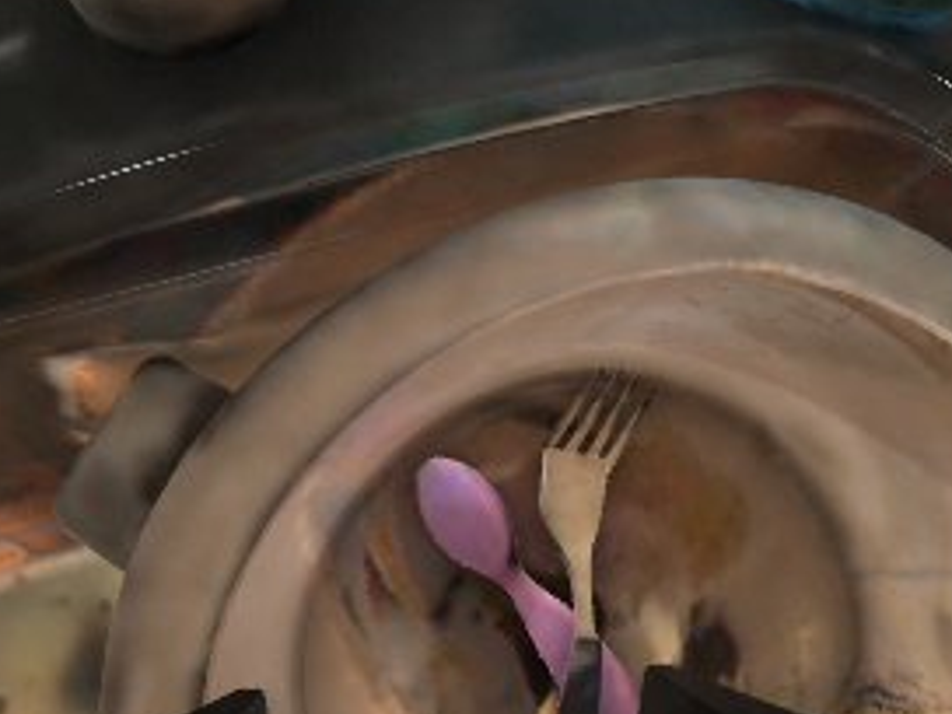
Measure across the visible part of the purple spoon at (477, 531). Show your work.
Physical size ≈ 7.7 cm
Edge pixels: (425, 462), (570, 654)
Size in pixels = √((570 − 425)² + (654 − 462)²) = 241 px
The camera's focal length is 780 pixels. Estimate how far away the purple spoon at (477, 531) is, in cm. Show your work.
Distance from the camera = focal length × physical size / size in pixels = 780 × 7.7 / 241 = 24.9 cm
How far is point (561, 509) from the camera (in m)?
0.244
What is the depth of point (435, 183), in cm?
14.0
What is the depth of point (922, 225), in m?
0.194
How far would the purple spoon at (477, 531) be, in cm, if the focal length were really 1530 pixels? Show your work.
Distance from the camera = focal length × physical size / size in pixels = 1530 × 7.7 / 241 = 48.9 cm
